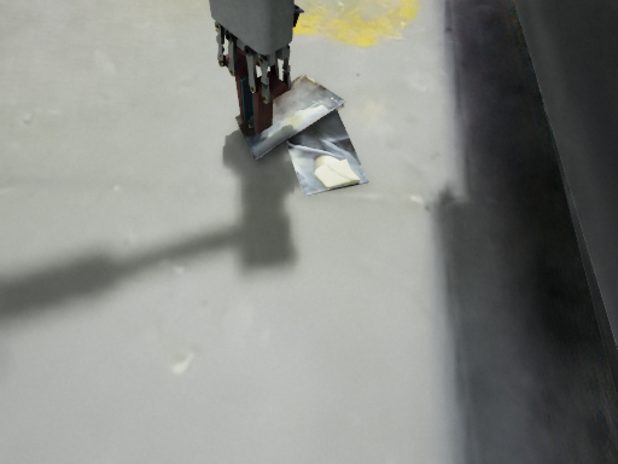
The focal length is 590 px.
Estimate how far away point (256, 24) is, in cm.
50.7
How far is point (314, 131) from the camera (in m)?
0.679
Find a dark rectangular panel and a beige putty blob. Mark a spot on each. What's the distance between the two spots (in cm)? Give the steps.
Dark rectangular panel: at (305, 152), depth: about 66.0 cm
Beige putty blob: at (328, 180), depth: about 62.9 cm
Gap across the image: about 4.2 cm
Depth gap = 66.0 - 62.9 = 3.1 cm
Straight-line distance = sqrt(gap across the image^2 + depth gap^2) = sqrt(4.2^2 + 3.1^2) = 5.2 cm
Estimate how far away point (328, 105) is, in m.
0.700
